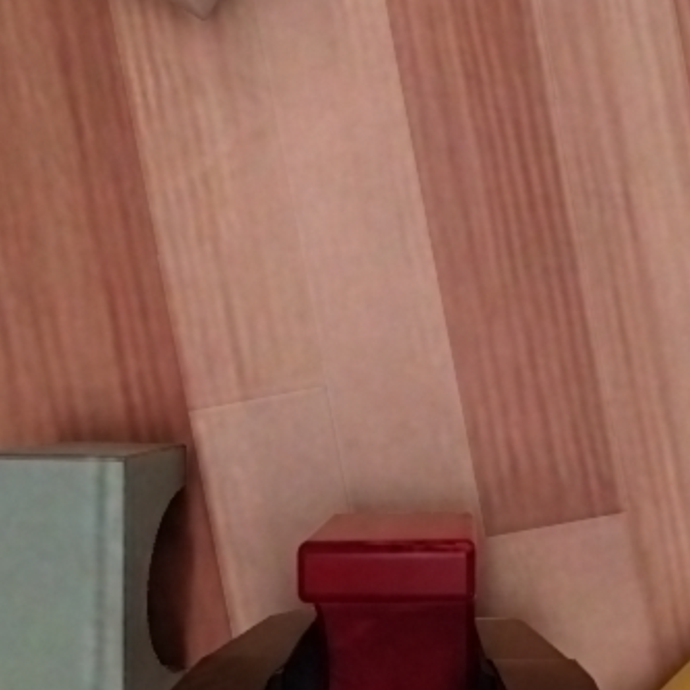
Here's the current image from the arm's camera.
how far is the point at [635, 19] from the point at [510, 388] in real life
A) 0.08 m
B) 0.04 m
A
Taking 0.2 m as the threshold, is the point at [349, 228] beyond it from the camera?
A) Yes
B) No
B
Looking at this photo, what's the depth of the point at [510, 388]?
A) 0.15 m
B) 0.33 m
A
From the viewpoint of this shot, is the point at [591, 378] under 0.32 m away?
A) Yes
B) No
A
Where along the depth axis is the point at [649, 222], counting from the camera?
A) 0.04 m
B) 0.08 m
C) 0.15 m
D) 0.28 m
C
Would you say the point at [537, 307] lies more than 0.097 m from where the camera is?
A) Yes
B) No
A
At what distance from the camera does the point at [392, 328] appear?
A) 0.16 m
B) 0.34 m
A
